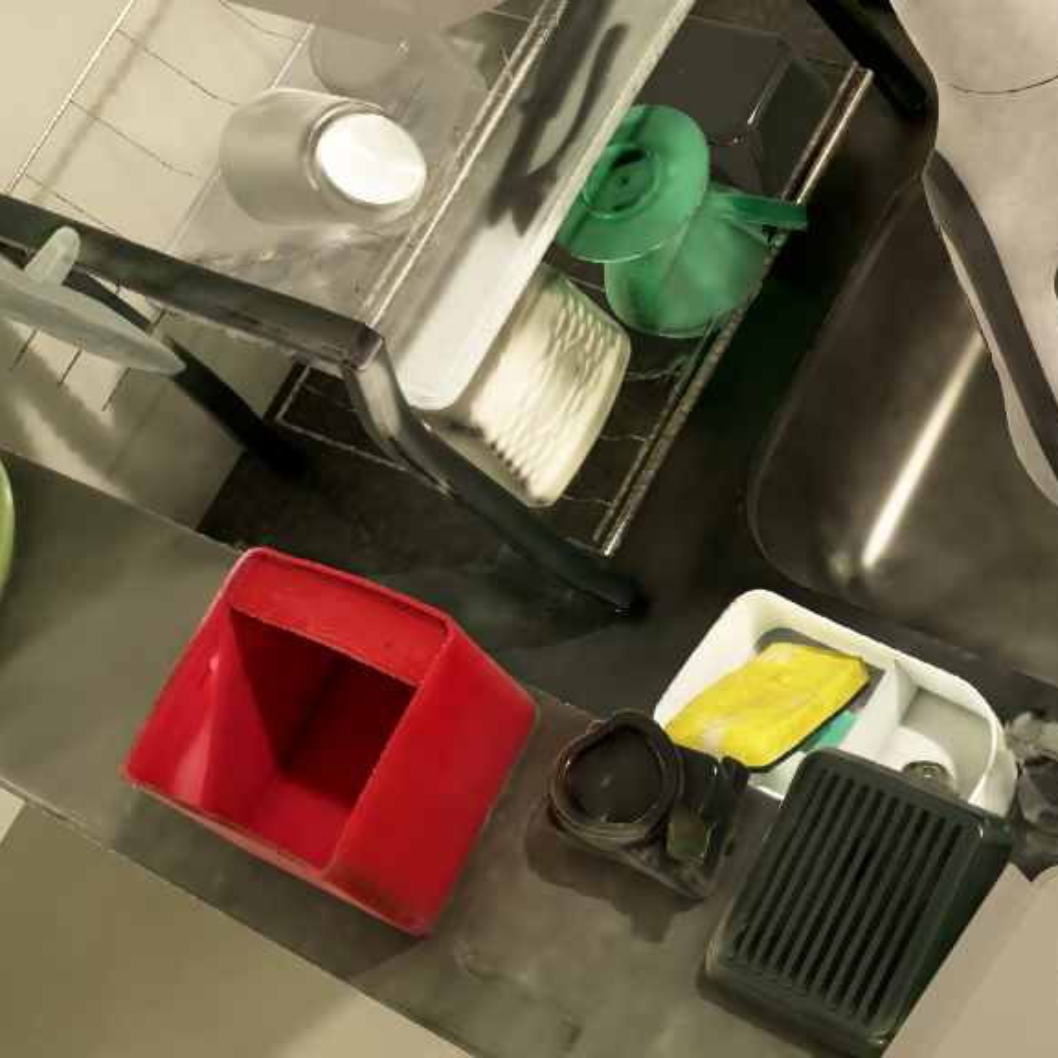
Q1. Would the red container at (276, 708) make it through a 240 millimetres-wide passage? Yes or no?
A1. Yes

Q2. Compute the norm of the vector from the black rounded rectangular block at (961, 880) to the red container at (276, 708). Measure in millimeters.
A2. ~323 millimetres

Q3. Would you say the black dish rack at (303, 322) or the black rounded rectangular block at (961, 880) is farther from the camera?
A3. The black dish rack

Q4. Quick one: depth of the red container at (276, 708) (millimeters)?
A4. ~873 millimetres

